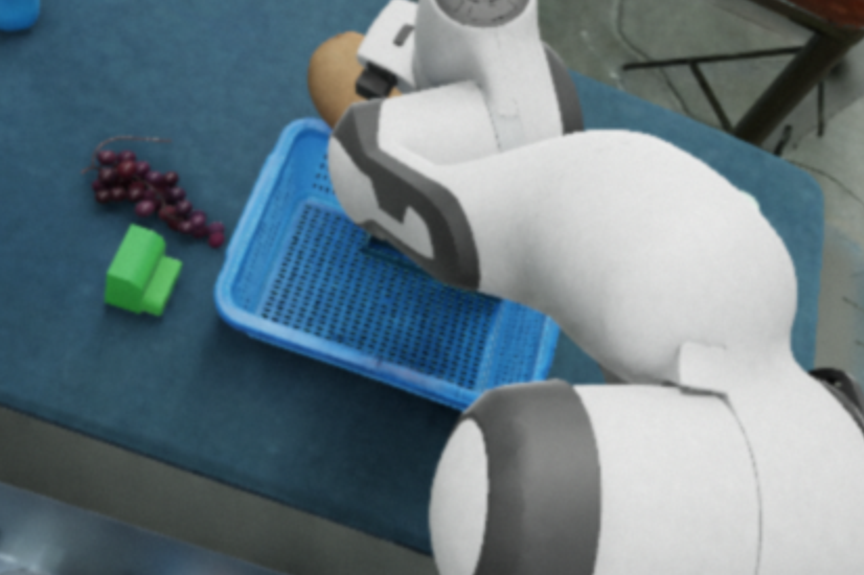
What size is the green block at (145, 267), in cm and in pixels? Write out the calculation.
Physical size ~ 8.4 cm
Opposite edges: (127, 309), (160, 236)
Size in the image = sqrt((160 - 127)**2 + (309 - 236)**2) = 80 px
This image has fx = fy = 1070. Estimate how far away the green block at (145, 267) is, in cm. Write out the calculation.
Distance from the camera = focal length * physical size / size in the image = 1070 * 8.4 / 80 = 112.3 cm
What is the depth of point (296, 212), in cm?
123.7
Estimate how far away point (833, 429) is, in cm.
44.2
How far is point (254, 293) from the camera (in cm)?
115.6
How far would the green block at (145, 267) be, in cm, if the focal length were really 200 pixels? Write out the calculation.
Distance from the camera = focal length * physical size / size in the image = 200 * 8.4 / 80 = 21.0 cm
